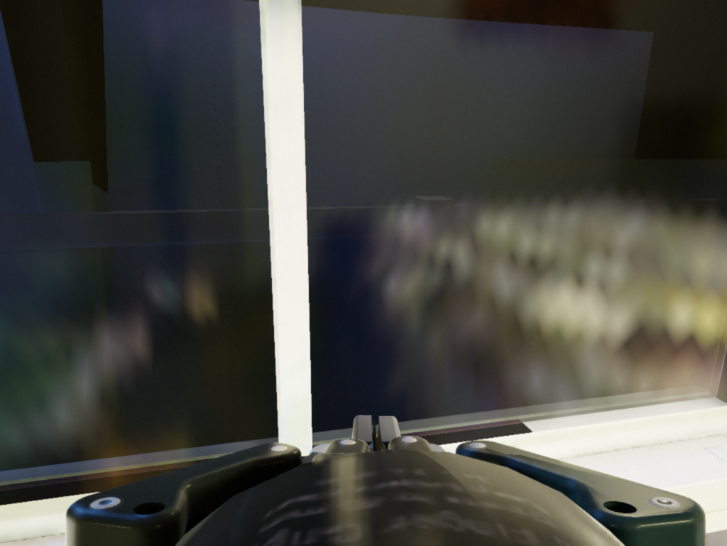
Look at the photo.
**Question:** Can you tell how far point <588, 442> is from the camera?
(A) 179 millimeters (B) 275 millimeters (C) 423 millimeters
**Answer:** B

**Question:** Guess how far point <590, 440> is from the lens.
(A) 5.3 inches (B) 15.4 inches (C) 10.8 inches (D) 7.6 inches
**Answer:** C

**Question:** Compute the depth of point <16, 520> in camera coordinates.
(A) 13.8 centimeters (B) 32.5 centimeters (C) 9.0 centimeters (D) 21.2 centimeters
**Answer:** D

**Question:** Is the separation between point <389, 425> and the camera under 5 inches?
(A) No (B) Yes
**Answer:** A

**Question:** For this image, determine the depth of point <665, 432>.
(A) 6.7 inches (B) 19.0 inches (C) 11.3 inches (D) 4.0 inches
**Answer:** C

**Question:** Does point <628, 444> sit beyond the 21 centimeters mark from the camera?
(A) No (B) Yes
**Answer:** B

